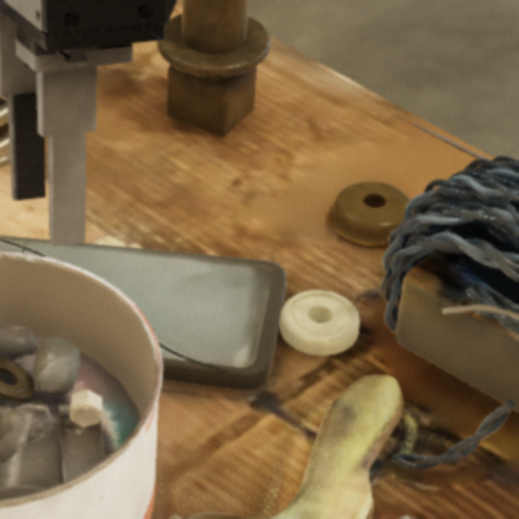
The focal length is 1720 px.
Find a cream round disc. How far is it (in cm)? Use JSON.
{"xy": [322, 306], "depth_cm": 80.0}
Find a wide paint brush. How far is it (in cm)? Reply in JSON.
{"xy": [358, 443], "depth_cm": 72.6}
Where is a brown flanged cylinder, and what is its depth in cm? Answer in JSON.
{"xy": [205, 42], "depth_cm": 88.9}
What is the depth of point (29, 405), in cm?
71.2
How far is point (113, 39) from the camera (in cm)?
59.3
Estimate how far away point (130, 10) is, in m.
0.591
